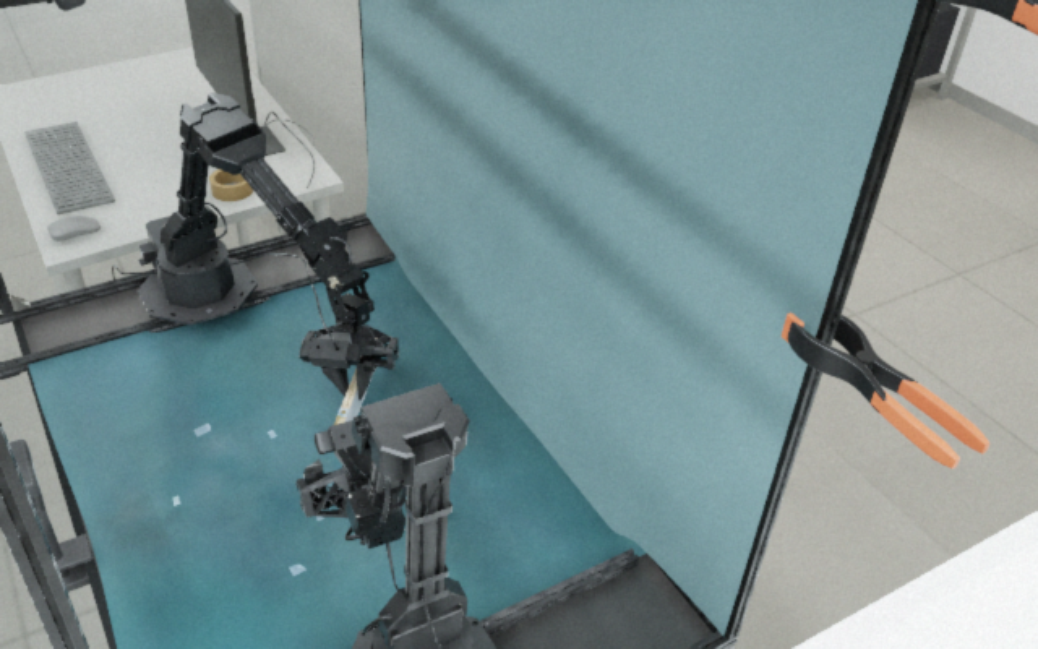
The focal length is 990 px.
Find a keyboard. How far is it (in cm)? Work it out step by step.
Location: (78, 182)
Edges: (42, 178), (94, 157)
Size in pixels = √((94 - 42)² + (178 - 157)²) = 56 px
Physical size ≈ 12.8 cm
Depth = focal length · physical size / size in pixels = 990 · 12.8 / 56 = 226.3 cm
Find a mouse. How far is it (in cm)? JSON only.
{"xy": [60, 227], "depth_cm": 205.3}
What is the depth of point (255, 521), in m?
1.487
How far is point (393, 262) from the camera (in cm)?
200.9
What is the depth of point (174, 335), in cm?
181.6
